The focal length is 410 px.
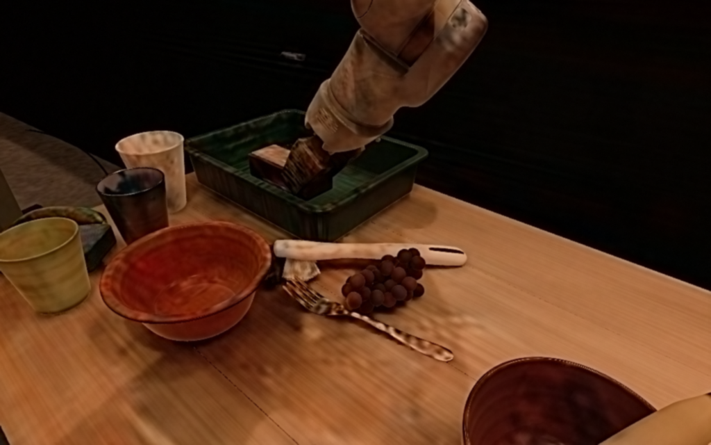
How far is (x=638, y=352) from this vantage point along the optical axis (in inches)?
16.47

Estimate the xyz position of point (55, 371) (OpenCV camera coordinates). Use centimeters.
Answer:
(-28.5, 14.1, 39.4)

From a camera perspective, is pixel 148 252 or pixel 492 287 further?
pixel 492 287

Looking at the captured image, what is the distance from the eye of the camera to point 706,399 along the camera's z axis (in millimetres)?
248

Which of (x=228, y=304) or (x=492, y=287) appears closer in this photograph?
(x=228, y=304)

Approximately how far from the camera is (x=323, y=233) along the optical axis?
1.786 ft

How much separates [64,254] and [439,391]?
1.305 feet

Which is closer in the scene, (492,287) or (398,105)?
(398,105)

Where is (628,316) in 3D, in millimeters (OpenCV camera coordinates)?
(302, 104, 461)

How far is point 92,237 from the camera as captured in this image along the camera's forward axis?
1.748 feet

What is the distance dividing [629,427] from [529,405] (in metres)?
0.077

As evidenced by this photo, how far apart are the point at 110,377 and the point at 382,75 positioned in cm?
38.5

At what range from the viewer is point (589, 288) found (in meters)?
0.499

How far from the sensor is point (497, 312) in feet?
1.523

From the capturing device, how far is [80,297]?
0.464 meters

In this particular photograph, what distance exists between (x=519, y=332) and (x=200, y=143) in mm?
571

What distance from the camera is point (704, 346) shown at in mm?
426
